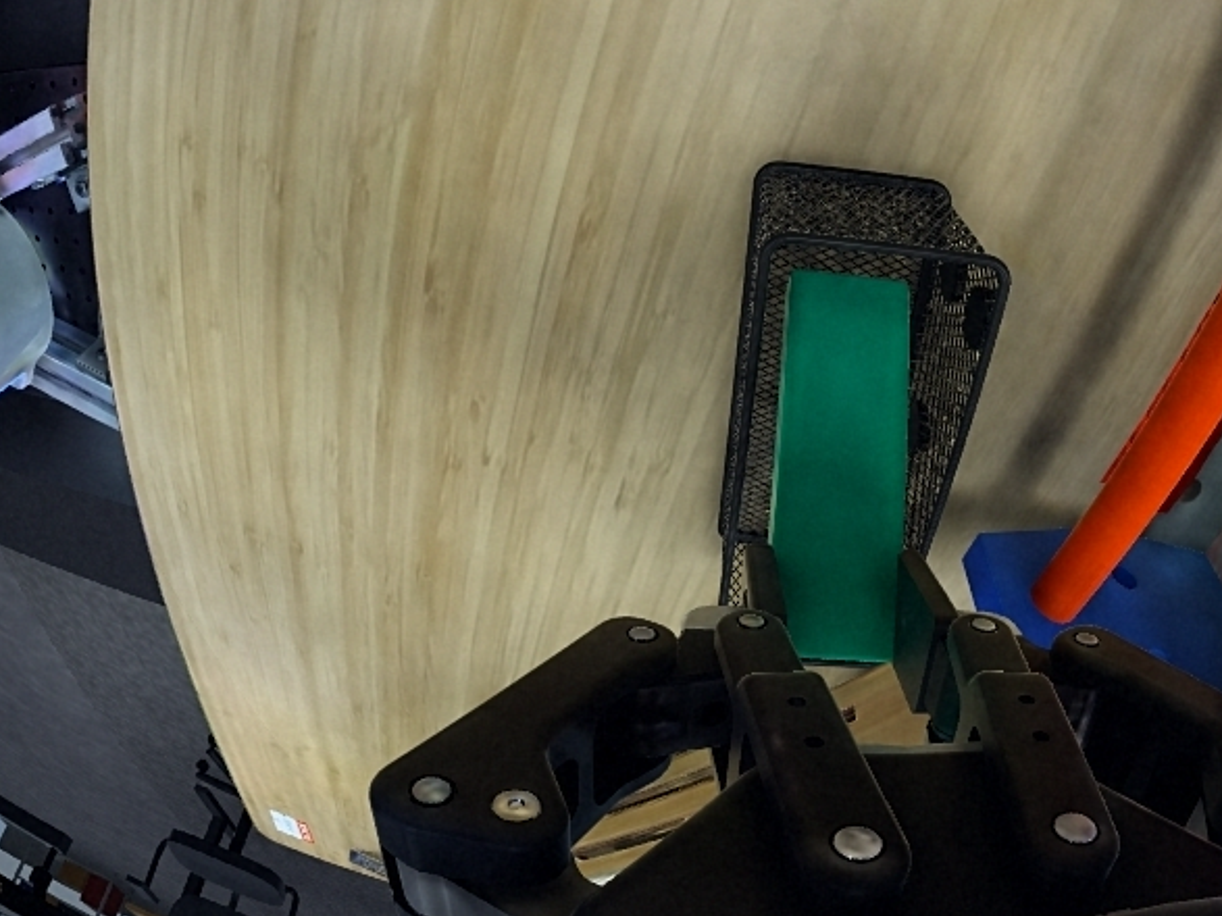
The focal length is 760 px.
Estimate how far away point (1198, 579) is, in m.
0.257
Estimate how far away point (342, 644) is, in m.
0.359
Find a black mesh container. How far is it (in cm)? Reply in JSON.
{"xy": [933, 255], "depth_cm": 16.0}
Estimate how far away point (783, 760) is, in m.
0.081
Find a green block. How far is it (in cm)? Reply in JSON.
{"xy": [846, 517], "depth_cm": 16.3}
